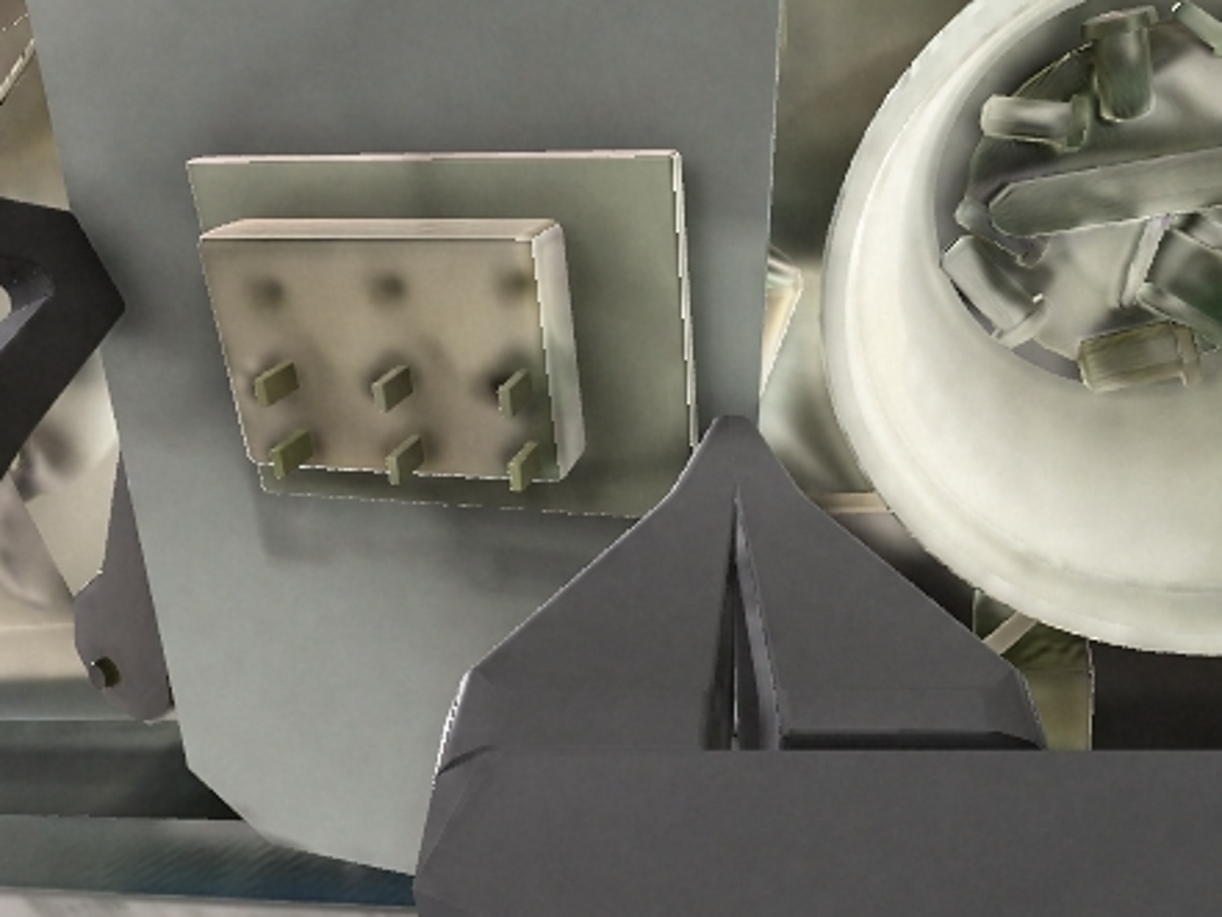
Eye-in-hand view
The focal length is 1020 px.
How wide should I open the fingers to get around the cream socket block at pixel x=361, y=355? 2.6 in
what depth is the cream socket block at pixel x=361, y=355 at 5.4 in
